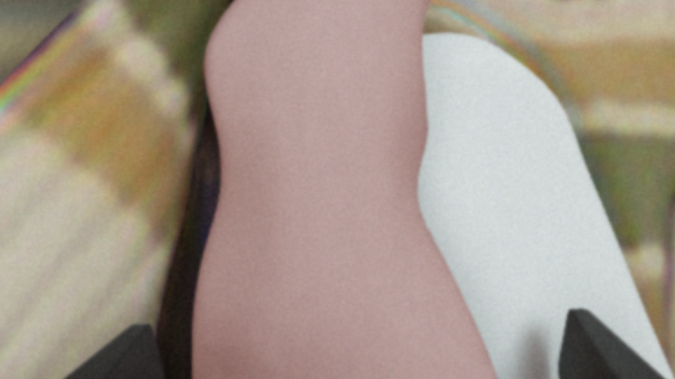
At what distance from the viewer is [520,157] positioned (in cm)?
13.3

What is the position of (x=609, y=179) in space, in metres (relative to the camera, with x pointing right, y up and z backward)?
(0.056, 0.002, -0.148)

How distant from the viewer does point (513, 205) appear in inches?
5.21

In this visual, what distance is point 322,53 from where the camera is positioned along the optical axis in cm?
11.7

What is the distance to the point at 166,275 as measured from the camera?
135 mm

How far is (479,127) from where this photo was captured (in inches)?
5.21

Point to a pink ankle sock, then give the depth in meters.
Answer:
[302,59], 0.117 meters

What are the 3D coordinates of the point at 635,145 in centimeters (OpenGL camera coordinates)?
(6.3, 0.9, -14.9)

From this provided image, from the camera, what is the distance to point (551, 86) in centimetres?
15.0

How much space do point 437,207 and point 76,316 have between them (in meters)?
0.06

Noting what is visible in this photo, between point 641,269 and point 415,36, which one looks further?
point 641,269

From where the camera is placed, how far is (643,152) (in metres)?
0.15

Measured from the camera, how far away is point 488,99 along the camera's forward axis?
133 millimetres

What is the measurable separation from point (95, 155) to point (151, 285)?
0.03 metres

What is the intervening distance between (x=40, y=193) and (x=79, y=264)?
13 mm

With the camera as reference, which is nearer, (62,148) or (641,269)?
(62,148)

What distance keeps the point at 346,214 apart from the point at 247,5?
39 mm
